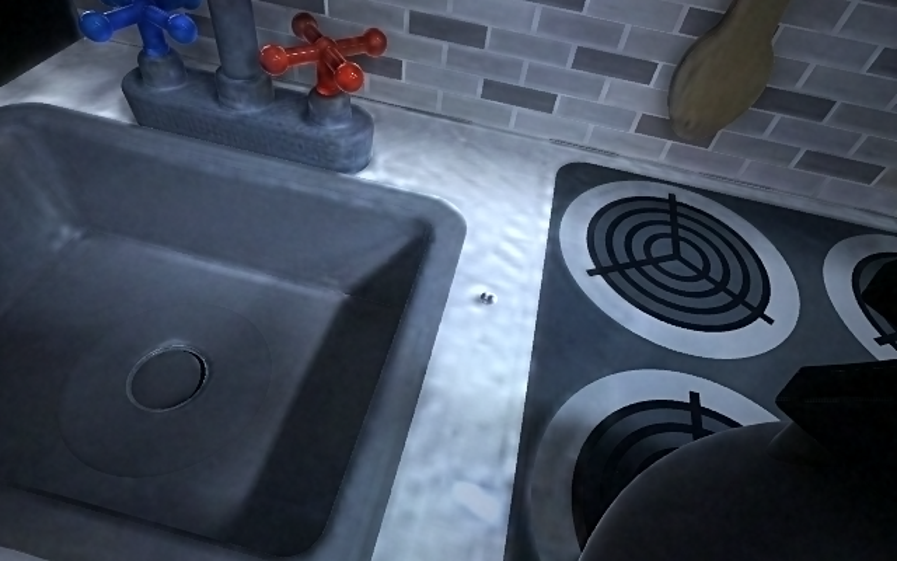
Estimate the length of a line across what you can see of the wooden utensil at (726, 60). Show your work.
Physical size ~ 4.3 cm
Edge pixels: (700, 35), (760, 93)
Size in pixels = sqrt((760 - 700)**2 + (93 - 35)**2) = 83 px
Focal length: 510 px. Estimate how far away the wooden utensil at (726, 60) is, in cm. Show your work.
Distance from the camera = focal length * physical size / size in pixels = 510 * 4.3 / 83 = 26.4 cm
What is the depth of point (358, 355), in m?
0.277
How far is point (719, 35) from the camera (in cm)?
23.9
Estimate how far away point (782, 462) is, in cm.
9.1
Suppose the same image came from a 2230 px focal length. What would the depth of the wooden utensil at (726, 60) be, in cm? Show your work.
Distance from the camera = focal length * physical size / size in pixels = 2230 * 4.3 / 83 = 115.5 cm
